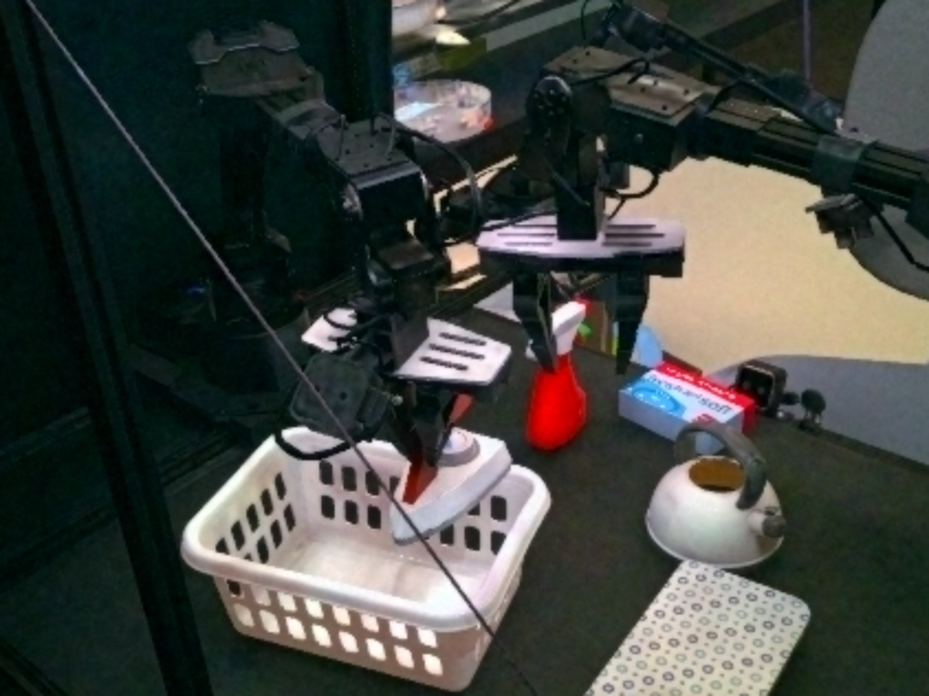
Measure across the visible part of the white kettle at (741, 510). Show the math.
Actual span ≈ 12.7 cm
Edges: (660, 478), (787, 529)
Span in pixels = √((787 − 660)² + (529 − 478)²) = 137 px
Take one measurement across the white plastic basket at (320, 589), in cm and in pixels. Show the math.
Actual span ≈ 23.0 cm
Edges: (241, 467), (396, 675)
Span in pixels = √((396 − 241)² + (675 − 467)²) = 259 px
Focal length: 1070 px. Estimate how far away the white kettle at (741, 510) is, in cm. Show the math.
Depth = focal length × actual span ÷ span in pixels = 1070 × 12.7 ÷ 137 = 99.2 cm
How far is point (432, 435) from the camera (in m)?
0.77
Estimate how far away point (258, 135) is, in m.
1.03
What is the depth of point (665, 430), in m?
1.15
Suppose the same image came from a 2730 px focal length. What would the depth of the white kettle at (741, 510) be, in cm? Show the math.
Depth = focal length × actual span ÷ span in pixels = 2730 × 12.7 ÷ 137 = 253.1 cm
